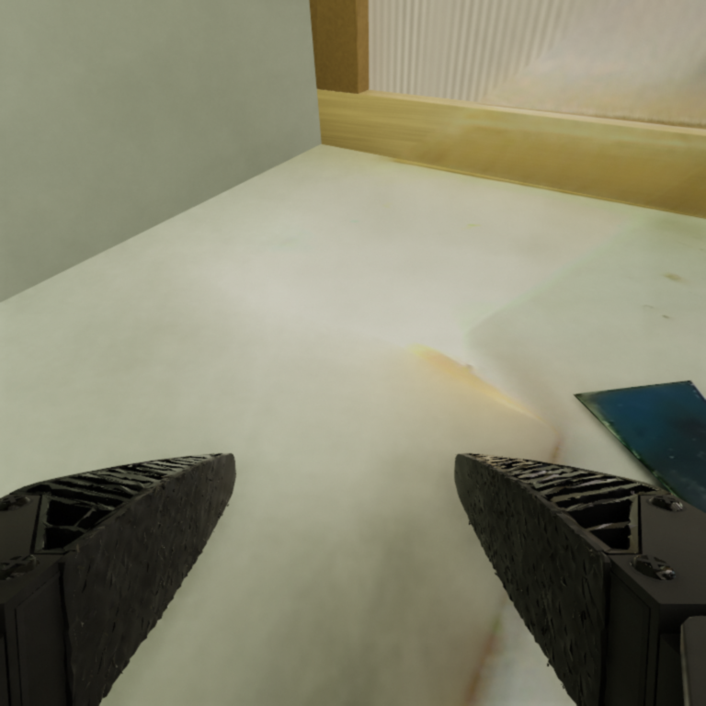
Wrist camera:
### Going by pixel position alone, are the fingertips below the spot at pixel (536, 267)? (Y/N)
Y.

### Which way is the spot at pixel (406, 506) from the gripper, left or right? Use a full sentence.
To center on the spot at pixel (406, 506), the arm must translate right.

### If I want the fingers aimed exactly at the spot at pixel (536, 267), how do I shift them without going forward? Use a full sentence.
Before approaching the spot at pixel (536, 267), the arm must first move 122 mm to the right and 80 mm up.

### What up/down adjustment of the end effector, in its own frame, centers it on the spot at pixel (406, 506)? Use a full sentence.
The up/down move of the end effector in its own frame that lines it up with the spot at pixel (406, 506) is 24 mm down.

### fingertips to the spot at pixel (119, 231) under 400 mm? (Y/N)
Y

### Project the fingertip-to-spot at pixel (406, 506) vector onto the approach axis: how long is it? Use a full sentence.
The forward offset of the spot at pixel (406, 506) from the gripper's fingertips along the approach axis is 21 mm.

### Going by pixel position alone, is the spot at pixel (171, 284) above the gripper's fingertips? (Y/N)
Y.

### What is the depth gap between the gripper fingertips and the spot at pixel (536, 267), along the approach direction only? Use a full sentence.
The fingertips would draw even with the spot at pixel (536, 267) after a forward move of 141 mm.

